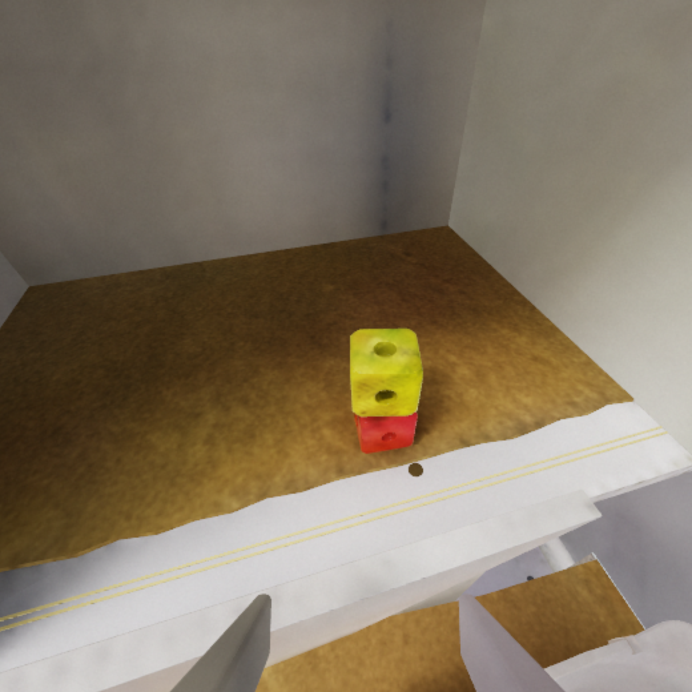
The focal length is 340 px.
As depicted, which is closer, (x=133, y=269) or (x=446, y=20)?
(x=446, y=20)

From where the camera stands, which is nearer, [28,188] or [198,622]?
[198,622]

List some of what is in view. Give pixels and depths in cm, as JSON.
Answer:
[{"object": "red block", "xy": [389, 427], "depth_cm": 19.3}, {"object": "yellow block", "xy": [393, 386], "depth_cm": 17.2}]

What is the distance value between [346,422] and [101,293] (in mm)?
301

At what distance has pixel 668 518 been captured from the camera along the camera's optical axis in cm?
53.9

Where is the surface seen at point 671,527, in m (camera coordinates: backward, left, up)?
(-0.528, -0.553, -0.310)

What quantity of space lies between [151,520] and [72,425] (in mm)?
105

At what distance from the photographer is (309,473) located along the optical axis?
204 mm

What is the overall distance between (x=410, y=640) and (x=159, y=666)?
0.274 metres

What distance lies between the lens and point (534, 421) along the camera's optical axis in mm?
223

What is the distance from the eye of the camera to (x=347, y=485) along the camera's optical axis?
19.8cm

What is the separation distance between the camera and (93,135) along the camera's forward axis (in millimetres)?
320

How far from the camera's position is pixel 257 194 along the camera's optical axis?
1.242 ft

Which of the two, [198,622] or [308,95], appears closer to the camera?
[198,622]

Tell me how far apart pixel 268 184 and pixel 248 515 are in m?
0.321

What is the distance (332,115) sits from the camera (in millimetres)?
350

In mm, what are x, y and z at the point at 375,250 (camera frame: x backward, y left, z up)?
(-410, -37, 107)

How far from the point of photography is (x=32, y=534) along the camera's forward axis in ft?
0.610
